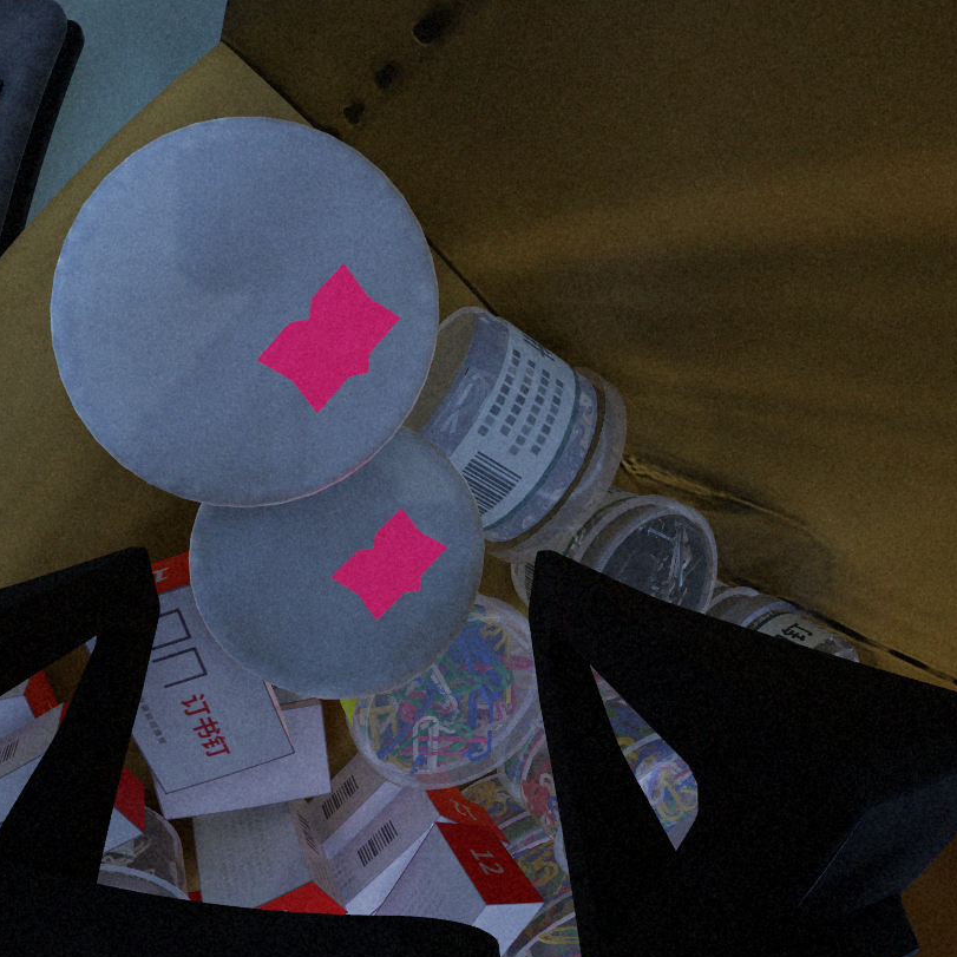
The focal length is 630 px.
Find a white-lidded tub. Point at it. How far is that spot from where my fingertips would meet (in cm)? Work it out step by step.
Where the fingertips would meet: pixel (338, 583), depth ≈ 10.5 cm
White-lidded tub: pixel (329, 362), depth ≈ 8.9 cm
Ahead = object depth − fingertip depth = 8.9 − 10.5 = -1.6 cm
Right of the fingertips ≈ 0.0 cm
Down from the fingertips ≈ -3.6 cm
Straight-line distance = √(ahead² + right² + down²) = √((-1.6)² + 0.0² + (-3.6)²) = 3.9 cm
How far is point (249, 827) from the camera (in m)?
0.162
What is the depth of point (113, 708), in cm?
8.4
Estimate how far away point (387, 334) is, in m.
0.092
